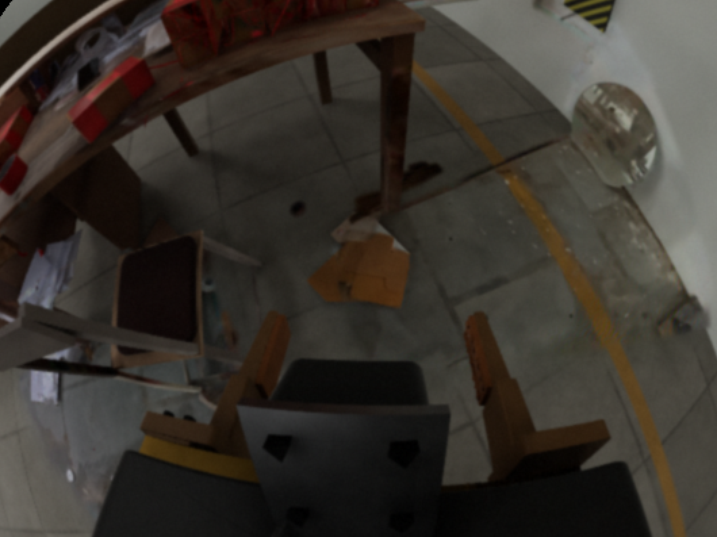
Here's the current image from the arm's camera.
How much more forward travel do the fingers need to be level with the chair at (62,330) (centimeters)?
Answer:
6.6
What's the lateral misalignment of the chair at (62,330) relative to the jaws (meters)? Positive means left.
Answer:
+0.390
